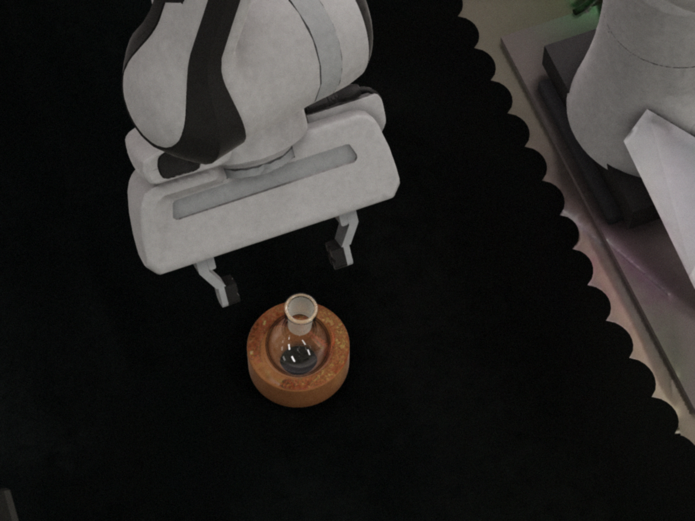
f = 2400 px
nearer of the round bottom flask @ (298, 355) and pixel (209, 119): Pixel (209, 119)
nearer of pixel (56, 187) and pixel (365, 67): Pixel (365, 67)
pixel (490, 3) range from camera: 6.7 ft
